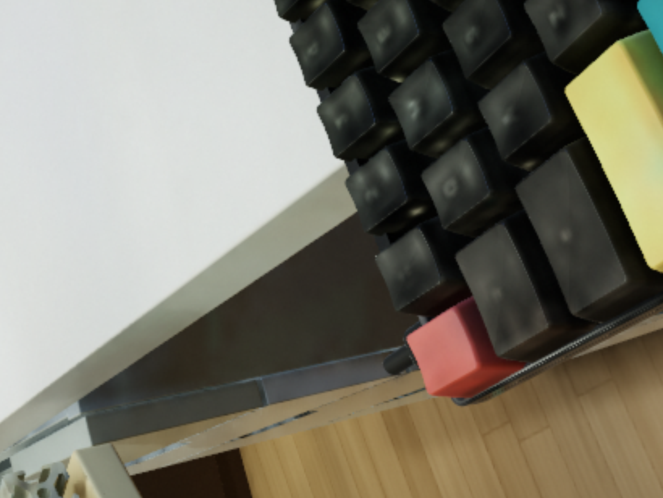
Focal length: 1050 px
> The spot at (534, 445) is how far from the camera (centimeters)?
124.3
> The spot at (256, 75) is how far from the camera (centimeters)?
32.6
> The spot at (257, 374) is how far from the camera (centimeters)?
60.6
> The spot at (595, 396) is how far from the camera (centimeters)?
116.4
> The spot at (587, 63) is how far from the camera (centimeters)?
19.7
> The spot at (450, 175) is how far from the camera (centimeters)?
21.4
